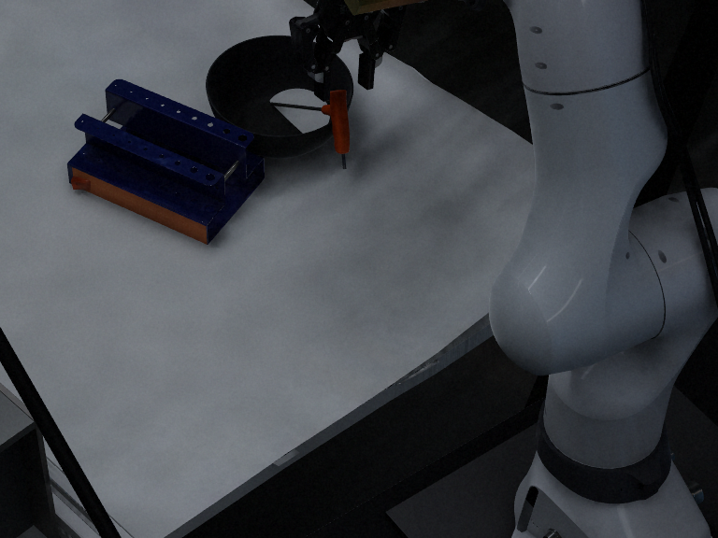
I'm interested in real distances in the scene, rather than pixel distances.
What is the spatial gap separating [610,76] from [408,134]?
2.506ft

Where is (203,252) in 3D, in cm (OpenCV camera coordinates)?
(-17.4, -1.8, 228.3)

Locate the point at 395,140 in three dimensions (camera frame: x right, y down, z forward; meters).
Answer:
(0.043, -0.150, 2.384)

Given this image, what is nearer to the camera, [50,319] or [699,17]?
[50,319]

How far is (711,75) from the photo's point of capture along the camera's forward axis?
12.441ft

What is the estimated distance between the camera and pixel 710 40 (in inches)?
151.07

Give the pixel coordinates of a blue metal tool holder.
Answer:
[179,156]

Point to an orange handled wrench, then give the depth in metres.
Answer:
[336, 109], 2.314 metres

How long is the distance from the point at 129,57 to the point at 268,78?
0.182 metres

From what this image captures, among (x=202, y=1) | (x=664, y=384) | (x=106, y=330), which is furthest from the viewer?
(x=202, y=1)

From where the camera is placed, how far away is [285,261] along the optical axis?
2276mm

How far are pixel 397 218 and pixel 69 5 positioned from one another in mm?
547

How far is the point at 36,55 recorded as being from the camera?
2496mm

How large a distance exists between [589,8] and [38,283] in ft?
2.807

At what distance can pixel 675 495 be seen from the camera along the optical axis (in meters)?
1.908

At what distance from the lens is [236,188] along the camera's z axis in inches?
92.42

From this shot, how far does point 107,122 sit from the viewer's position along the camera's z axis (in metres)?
2.419

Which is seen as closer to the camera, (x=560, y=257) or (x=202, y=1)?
(x=560, y=257)

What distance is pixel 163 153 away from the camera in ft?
7.455
